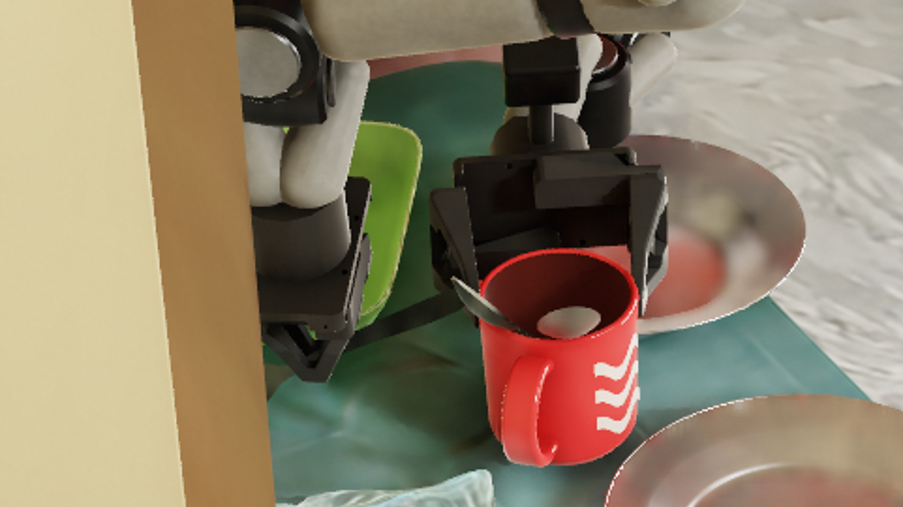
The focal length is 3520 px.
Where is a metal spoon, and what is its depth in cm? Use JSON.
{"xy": [550, 325], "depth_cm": 182.6}
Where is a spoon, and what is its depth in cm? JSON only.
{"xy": [466, 295], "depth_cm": 184.2}
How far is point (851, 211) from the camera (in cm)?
334.7
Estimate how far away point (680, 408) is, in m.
1.957
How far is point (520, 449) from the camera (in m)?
1.845
